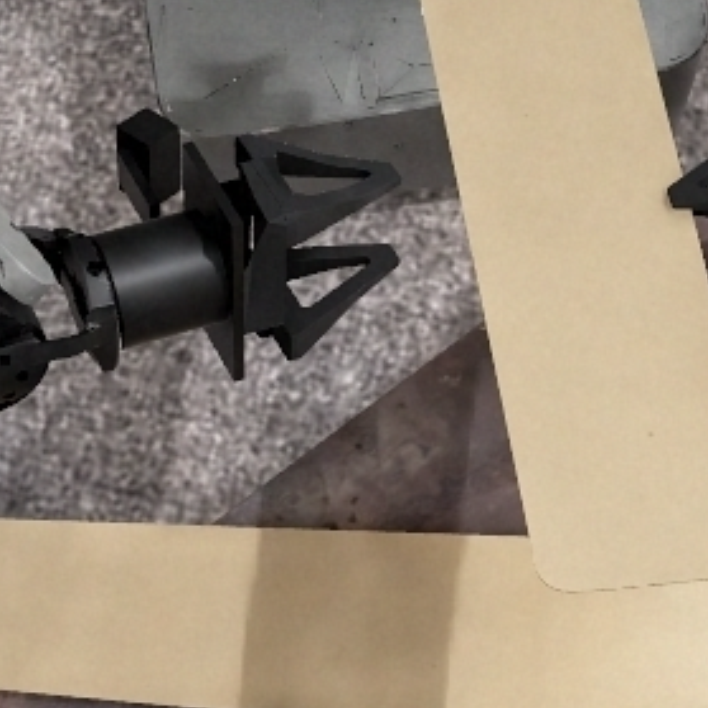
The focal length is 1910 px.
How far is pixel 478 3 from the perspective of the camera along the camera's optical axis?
110.3 centimetres

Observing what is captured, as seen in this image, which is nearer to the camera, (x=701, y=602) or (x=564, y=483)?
(x=564, y=483)

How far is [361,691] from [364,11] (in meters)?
0.794

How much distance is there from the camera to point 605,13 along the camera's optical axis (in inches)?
42.68

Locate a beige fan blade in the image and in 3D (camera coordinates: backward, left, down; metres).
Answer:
(539, 21), at (-1.087, -0.105, -0.189)

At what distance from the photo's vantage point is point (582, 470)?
0.853 metres

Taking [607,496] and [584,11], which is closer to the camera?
[607,496]

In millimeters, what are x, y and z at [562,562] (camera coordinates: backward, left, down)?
(-817, -89, 89)

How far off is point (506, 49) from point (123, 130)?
0.235m

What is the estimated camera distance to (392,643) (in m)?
1.114

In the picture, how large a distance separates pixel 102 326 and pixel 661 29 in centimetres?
95.6

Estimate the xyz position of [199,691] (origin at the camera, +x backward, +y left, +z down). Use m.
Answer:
(-1.109, 0.090, 0.196)

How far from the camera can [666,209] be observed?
0.965 metres

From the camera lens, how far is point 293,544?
3.726ft

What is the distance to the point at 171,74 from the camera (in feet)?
5.580

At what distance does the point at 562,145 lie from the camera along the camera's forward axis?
101.0 centimetres

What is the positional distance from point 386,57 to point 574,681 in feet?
2.492
